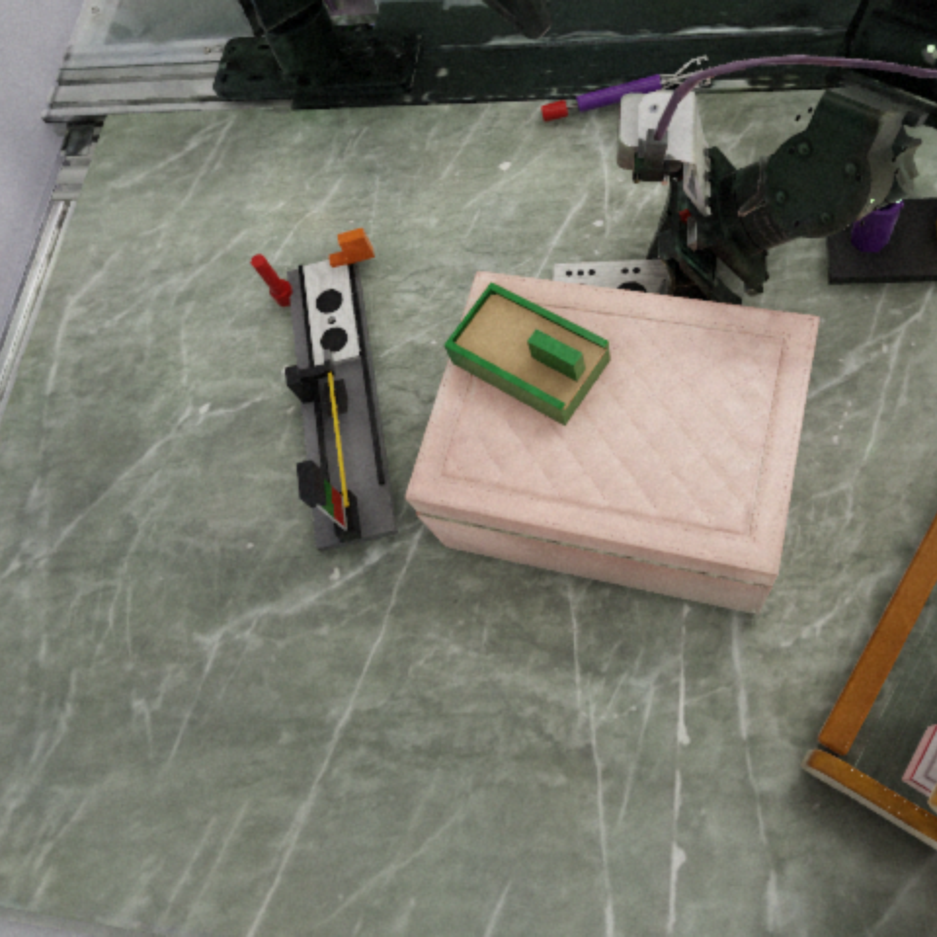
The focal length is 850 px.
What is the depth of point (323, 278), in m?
0.72
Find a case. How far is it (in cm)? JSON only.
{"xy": [479, 366], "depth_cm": 53.5}
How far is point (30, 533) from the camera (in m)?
0.70
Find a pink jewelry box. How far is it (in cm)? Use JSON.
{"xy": [615, 500], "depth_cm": 51.2}
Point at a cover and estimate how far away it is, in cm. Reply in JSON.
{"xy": [535, 342], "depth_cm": 51.2}
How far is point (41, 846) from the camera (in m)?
0.61
